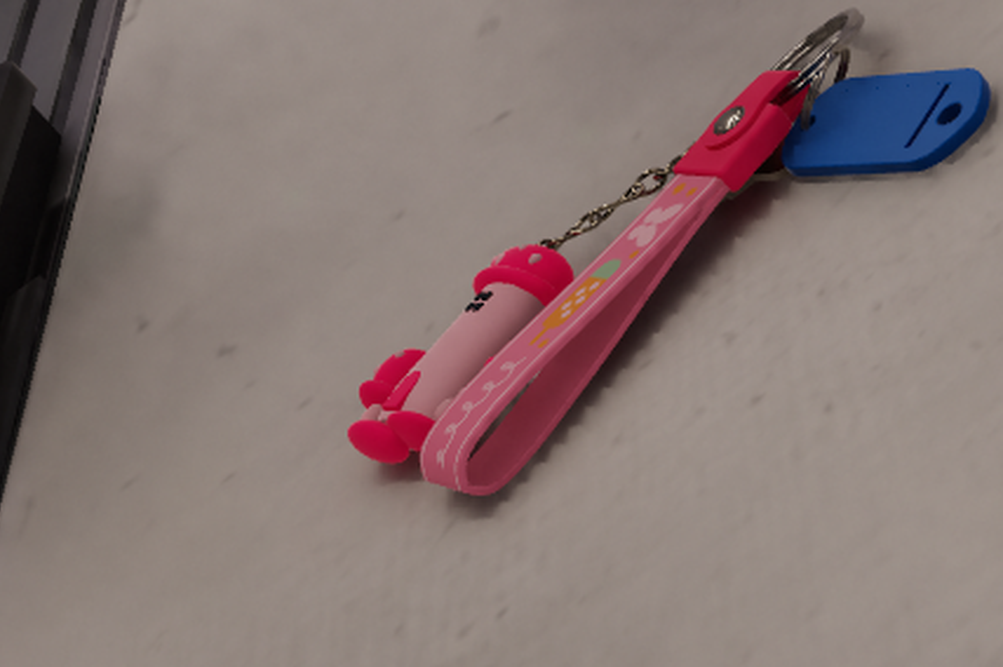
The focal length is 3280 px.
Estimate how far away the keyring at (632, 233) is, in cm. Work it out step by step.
Real size ≈ 12.3 cm
Edge pixels: (415, 450), (857, 9)
Size in pixels = √((857 - 415)² + (450 - 9)²) = 624 px
Distance from the camera = focal length · real size / size in pixels = 3280 · 12.3 / 624 = 64.7 cm
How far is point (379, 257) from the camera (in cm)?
70.8
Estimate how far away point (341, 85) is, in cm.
80.7
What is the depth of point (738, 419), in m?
0.551
